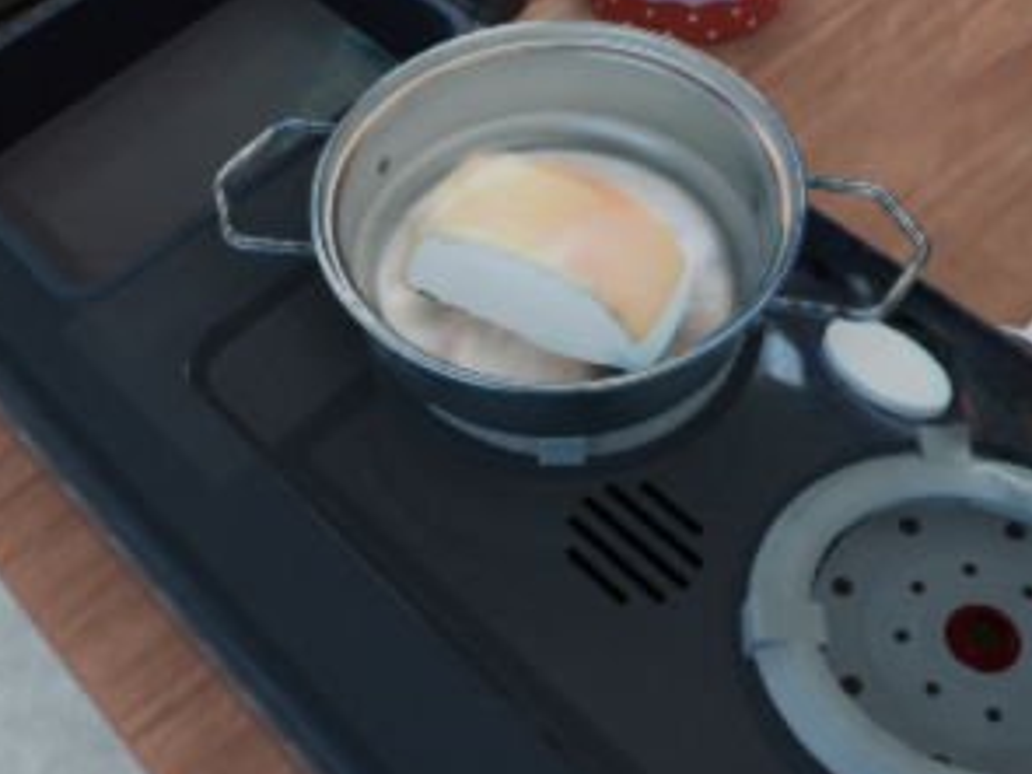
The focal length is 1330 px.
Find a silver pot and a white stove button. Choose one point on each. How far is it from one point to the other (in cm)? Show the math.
Silver pot: at (711, 187), depth ≈ 30.2 cm
White stove button: at (893, 376), depth ≈ 28.3 cm
Difference in the image plane ≈ 5.4 cm
Depth difference = 30.2 − 28.3 = 1.9 cm
Distance = √(difference in the image plane² + depth difference²) = √(5.4² + 1.9²) = 5.7 cm
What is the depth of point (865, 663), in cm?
25.1
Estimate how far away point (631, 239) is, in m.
0.27
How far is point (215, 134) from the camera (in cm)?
38.5
